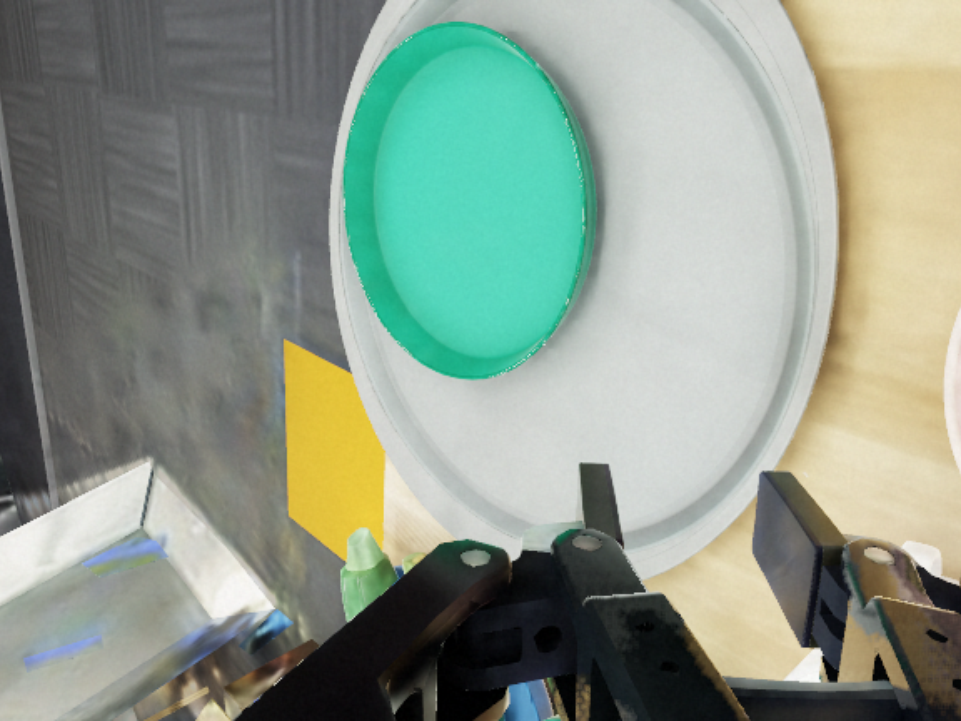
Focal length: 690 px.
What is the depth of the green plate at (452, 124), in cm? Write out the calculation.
Actual size ≈ 18.4 cm
Opposite edges: (456, 22), (482, 378)
Size in the image = sqrt((482 - 456)^2 + (378 - 22)^2) = 357 px
Distance from the camera = focal length * actual size / size in the image = 690 * 18.4 / 357 = 35.6 cm
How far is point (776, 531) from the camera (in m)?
0.149
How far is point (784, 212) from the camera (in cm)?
27.4
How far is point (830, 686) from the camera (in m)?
0.089
